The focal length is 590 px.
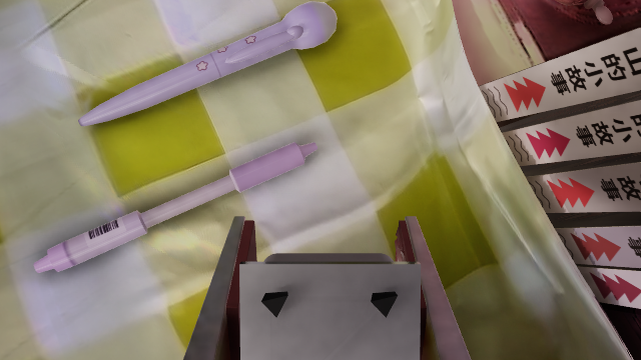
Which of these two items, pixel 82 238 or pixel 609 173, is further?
pixel 82 238

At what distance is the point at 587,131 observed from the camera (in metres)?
0.195

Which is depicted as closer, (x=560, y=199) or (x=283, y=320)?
(x=283, y=320)

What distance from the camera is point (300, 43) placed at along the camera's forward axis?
0.932ft

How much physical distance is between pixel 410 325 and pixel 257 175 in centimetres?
18.8

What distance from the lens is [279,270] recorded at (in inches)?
3.47

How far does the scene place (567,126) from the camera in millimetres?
204

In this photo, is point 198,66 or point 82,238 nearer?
point 82,238

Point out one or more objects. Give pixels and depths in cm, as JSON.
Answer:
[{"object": "light purple pen", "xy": [258, 175], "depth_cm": 27.1}]

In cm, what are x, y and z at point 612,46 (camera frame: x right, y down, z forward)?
(8.5, -3.9, 17.2)

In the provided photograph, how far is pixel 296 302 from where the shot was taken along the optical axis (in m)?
0.088

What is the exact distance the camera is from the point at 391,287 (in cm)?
8.8

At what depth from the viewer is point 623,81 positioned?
0.174 m

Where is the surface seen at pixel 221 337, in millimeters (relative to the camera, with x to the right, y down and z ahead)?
(-24, 38, 141)

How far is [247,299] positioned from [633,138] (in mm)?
140

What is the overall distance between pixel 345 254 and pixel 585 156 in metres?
0.132

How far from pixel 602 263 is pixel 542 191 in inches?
1.40

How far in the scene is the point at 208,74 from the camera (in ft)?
0.910
